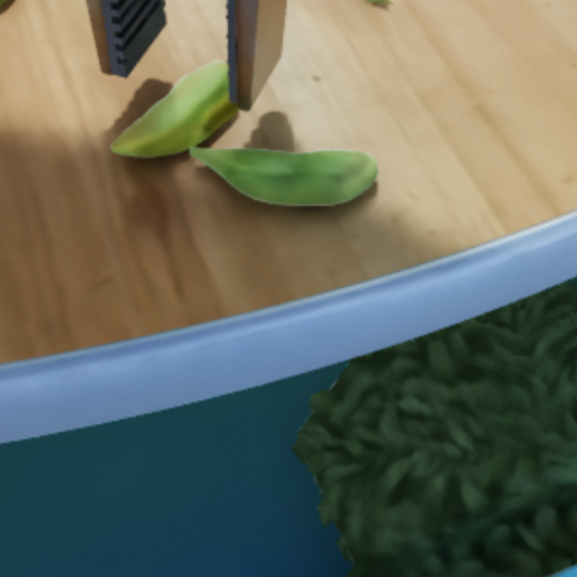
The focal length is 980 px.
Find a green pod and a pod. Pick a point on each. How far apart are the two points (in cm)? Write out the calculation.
Green pod: at (278, 177), depth ≈ 23.2 cm
Pod: at (199, 98), depth ≈ 24.7 cm
Offset in the image plane ≈ 3.0 cm
Depth offset = 24.7 − 23.2 = 1.5 cm
Distance = √(offset in the image plane² + depth offset²) = √(3.0² + 1.5²) = 3.4 cm
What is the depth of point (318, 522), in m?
0.374
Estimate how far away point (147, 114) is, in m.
0.243
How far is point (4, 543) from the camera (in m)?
0.330
